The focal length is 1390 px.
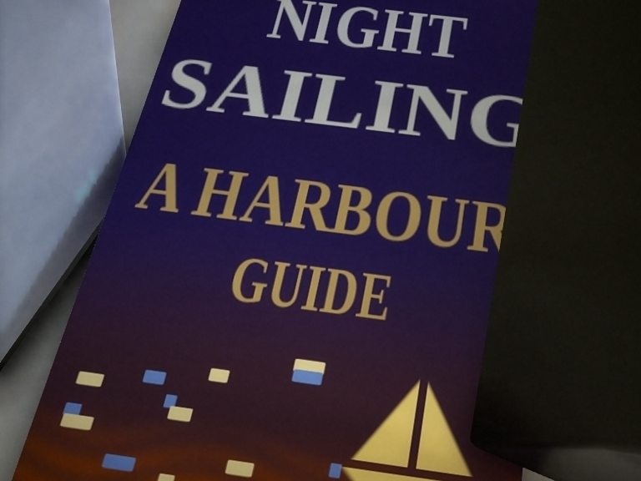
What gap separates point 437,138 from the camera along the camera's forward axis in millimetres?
350

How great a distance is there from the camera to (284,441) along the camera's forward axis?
29.3 cm

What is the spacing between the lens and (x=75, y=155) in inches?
12.94

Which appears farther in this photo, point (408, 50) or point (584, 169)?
point (408, 50)

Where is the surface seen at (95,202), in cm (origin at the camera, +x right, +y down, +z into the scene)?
(-5.6, -1.0, 34.9)

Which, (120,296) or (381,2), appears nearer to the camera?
(120,296)

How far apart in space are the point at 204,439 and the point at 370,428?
1.38 inches

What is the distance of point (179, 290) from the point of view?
0.319 m

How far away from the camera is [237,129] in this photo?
0.352 meters

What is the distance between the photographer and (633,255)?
211 millimetres

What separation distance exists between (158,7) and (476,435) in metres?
0.198

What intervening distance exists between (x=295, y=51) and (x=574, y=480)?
5.96 inches

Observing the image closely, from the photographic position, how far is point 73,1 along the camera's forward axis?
30.2cm

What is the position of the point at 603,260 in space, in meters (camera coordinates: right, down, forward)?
(0.044, 0.003, 0.217)

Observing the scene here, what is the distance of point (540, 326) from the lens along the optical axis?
0.238 m

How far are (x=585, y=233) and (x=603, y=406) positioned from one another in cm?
3.9

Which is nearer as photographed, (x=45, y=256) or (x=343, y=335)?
(x=343, y=335)

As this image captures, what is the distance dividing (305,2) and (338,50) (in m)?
0.022

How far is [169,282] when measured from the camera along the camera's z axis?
1.050ft

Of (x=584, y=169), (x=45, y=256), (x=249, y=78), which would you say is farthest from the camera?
(x=249, y=78)

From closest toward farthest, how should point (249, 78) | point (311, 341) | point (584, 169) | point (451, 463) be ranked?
point (584, 169) → point (451, 463) → point (311, 341) → point (249, 78)

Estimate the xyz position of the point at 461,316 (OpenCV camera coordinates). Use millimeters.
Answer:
(32, 17, 314)

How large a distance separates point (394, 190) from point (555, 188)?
0.125m
